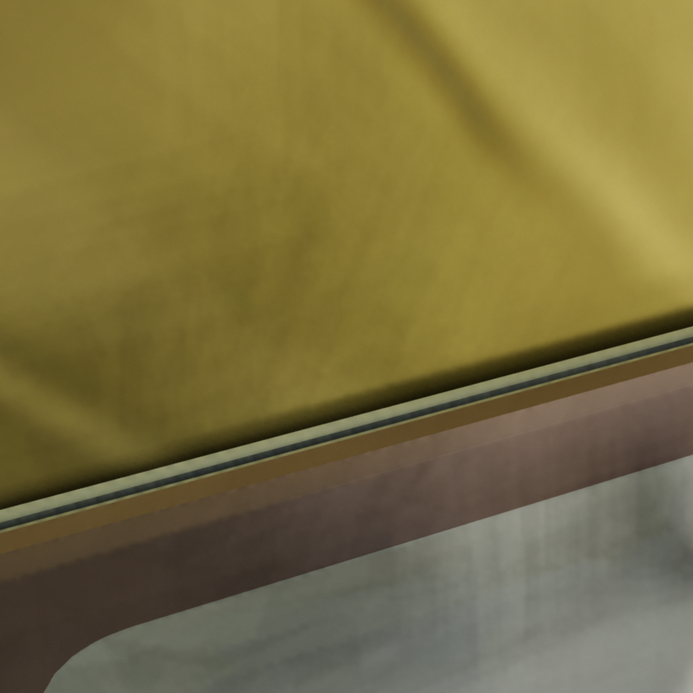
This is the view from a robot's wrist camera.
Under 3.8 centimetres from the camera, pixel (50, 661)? No
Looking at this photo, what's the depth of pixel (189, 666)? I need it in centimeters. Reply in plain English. Looks like 9.0 centimetres.
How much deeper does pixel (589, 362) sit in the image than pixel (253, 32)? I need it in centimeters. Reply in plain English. Pixel (589, 362) is 2.3 centimetres farther back.
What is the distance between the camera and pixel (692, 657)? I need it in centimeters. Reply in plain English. Roughly 11.7 centimetres.
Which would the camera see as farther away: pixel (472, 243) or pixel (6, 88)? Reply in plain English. Pixel (472, 243) is further.
